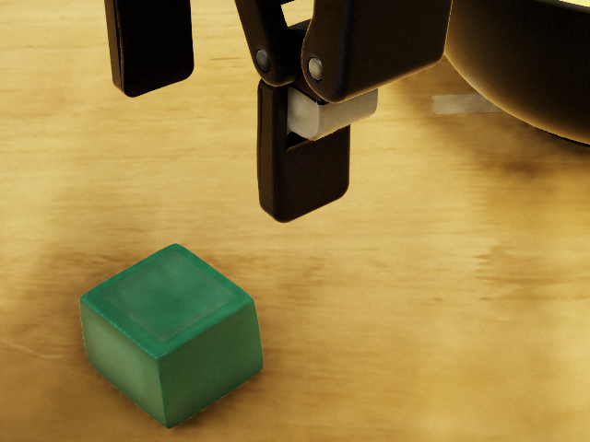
* **real distance the spot at pixel column 383, row 299 to the green block @ column 182, row 342:** 7.1 cm
* **the green block @ column 182, row 342 distance from viewpoint:** 32.1 cm
* **camera proximity the spot at pixel column 383, row 299 vs the spot at pixel column 166, row 153:** the spot at pixel column 383, row 299
* **far object the spot at pixel column 370, row 412 vs the spot at pixel column 47, row 186:** the spot at pixel column 47, row 186
* **the spot at pixel column 37, row 242 distance from lens:** 39.3 cm
* **farther one between the spot at pixel column 94, row 115 and the spot at pixel column 161, row 50:** the spot at pixel column 94, row 115
